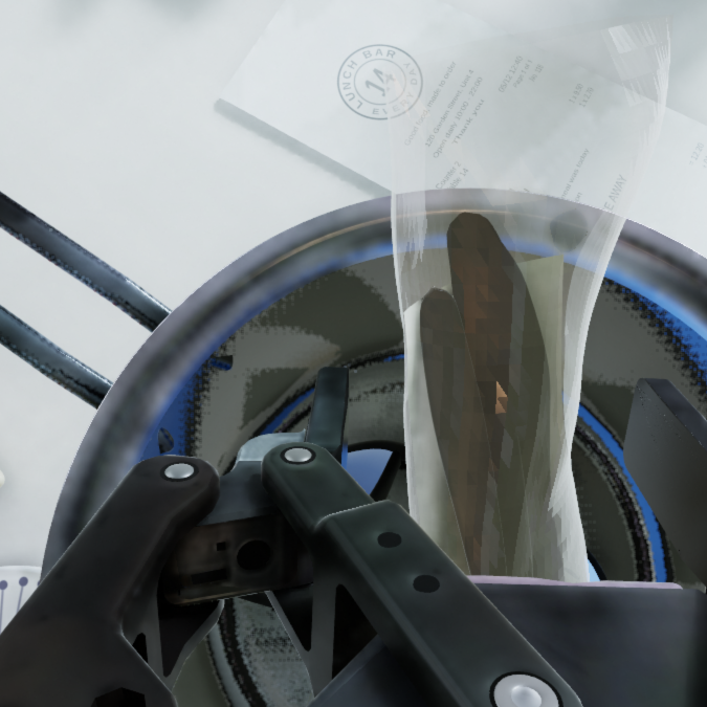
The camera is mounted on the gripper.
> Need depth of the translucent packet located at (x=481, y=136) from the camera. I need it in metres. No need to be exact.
Somewhere near 0.12 meters.
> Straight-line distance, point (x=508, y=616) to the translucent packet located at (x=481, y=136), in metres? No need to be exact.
About 0.07 meters, straight-line.
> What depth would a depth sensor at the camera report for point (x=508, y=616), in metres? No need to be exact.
About 0.09 meters from the camera.
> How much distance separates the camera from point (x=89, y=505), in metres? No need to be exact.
Estimated at 0.15 meters.
